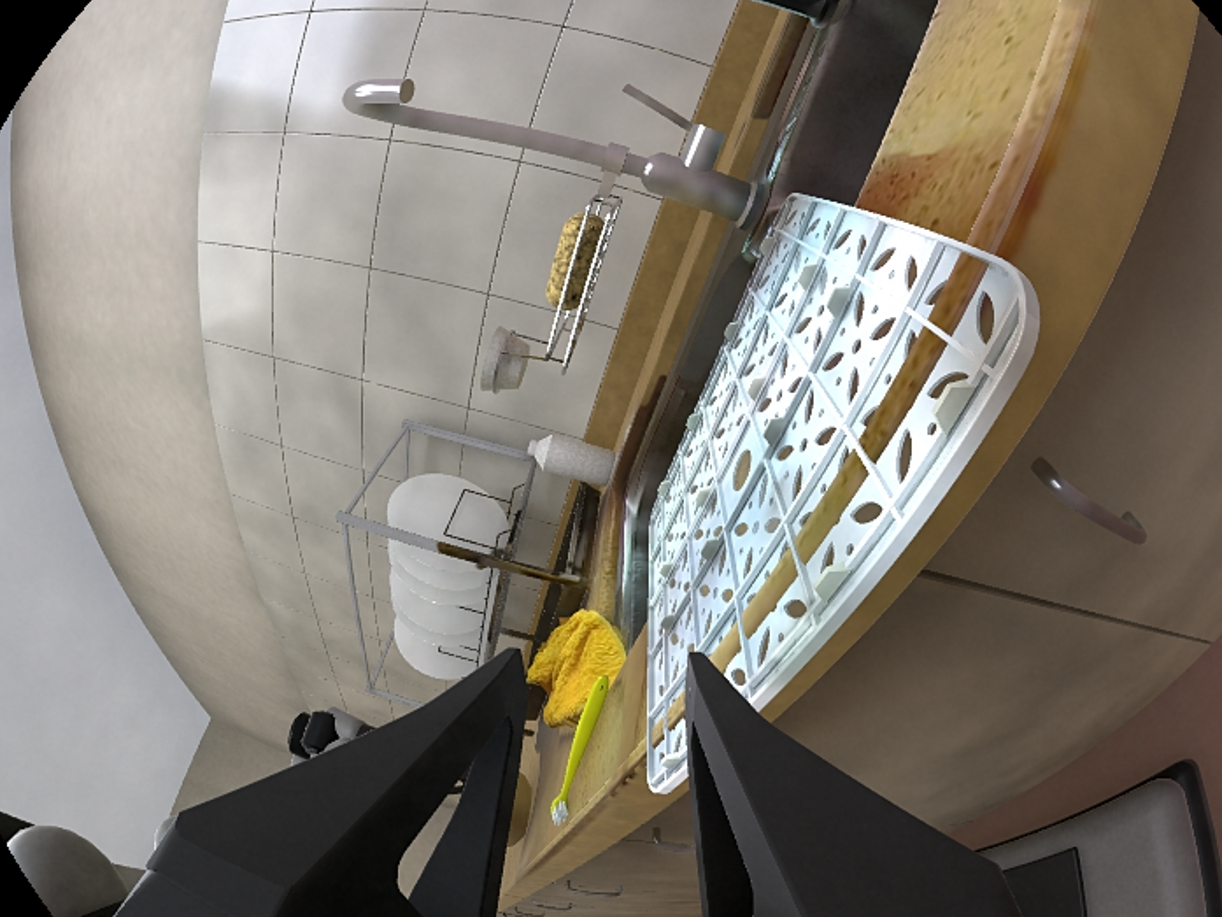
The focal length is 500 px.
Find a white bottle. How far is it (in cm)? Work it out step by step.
Pixel: (556, 454)
Edge pixels: (536, 448), (611, 469)
Size in pixels = sqrt((611 - 536)**2 + (469 - 448)**2) = 78 px
Real size ~ 11.7 cm
Distance = focal length * real size / size in pixels = 500 * 11.7 / 78 = 75.0 cm
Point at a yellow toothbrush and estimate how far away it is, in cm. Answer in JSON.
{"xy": [579, 740], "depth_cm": 38.1}
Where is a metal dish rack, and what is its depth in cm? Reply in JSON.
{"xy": [500, 563], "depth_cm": 61.4}
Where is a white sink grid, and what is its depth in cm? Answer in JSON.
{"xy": [754, 411], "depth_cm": 22.4}
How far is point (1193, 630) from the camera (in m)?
0.271
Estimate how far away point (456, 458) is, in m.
0.852
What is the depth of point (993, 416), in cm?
8.5
